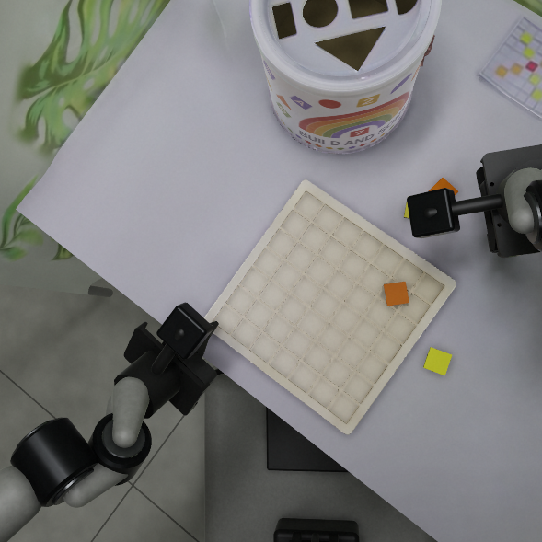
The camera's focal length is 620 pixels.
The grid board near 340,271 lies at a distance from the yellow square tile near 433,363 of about 15.2 cm.
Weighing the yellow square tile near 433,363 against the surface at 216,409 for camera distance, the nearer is the yellow square tile near 433,363.
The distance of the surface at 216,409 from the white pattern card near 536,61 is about 88.4 cm.
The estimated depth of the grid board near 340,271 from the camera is 76.0 cm.
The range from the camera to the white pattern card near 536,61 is 76.1 cm.
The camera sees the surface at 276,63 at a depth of 57.6 cm.
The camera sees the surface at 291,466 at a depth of 127.2 cm.
